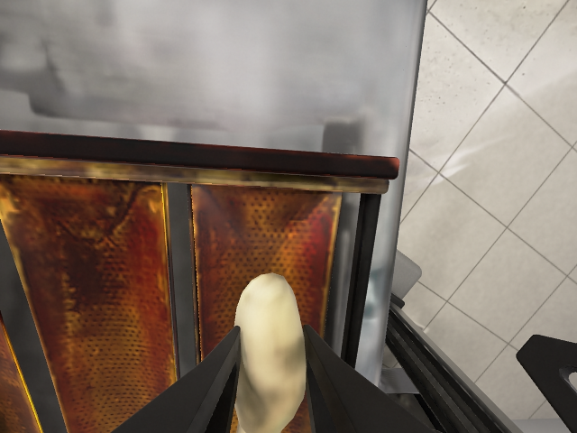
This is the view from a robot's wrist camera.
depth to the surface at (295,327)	9 cm
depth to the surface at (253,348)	9 cm
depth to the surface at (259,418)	9 cm
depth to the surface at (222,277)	14 cm
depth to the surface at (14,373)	15 cm
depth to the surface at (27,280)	13 cm
